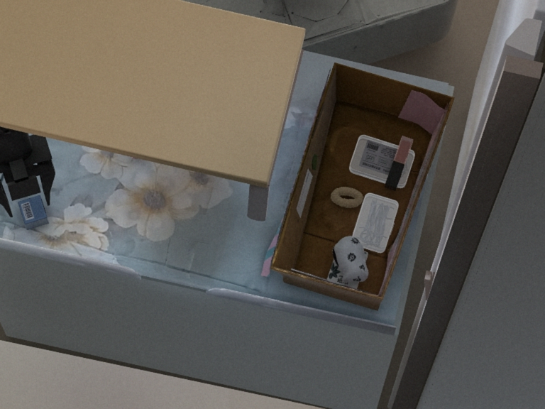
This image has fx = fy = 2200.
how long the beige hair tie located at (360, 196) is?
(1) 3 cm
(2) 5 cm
2
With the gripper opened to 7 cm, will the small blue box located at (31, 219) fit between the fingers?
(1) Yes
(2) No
1
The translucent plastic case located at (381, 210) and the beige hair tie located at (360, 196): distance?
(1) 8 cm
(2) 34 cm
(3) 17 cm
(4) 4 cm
4
